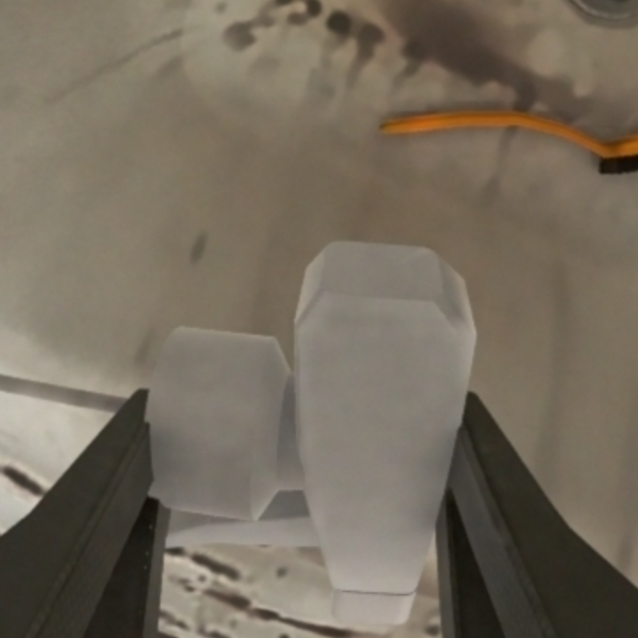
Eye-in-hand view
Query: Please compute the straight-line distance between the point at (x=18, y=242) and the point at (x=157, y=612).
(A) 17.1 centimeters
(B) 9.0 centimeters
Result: A
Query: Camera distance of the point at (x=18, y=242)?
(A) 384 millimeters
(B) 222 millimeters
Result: B
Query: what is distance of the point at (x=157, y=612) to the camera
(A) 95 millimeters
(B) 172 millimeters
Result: A
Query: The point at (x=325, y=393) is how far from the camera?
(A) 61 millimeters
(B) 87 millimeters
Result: B
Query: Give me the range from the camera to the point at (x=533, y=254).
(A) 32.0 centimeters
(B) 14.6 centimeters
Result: A
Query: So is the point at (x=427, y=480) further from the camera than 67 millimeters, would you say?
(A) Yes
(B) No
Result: A
